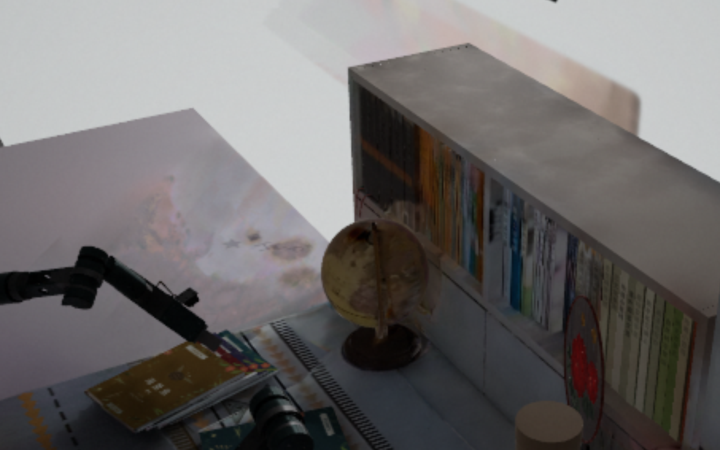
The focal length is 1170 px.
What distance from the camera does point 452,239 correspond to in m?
2.072

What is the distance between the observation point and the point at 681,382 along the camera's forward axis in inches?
61.99

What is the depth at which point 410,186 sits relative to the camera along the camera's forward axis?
215.5cm

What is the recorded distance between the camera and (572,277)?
5.913ft

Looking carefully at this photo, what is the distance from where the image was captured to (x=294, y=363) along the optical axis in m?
2.166

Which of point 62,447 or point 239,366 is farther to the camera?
point 239,366

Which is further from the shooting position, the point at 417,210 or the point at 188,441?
the point at 417,210

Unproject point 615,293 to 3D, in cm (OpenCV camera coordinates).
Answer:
(36.7, 9.8, 166.9)

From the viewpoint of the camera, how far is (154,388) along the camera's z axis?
206.0 centimetres

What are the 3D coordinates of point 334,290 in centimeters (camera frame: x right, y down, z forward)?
(-4.4, 11.4, 204.9)

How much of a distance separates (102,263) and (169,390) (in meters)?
0.280

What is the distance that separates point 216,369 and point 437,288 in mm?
423

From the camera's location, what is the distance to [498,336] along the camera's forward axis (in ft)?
6.433

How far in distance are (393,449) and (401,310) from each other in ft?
0.822

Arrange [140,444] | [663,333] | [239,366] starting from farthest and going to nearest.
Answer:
[239,366]
[140,444]
[663,333]

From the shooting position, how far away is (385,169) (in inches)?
88.00

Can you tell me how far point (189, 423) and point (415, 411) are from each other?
1.275 feet
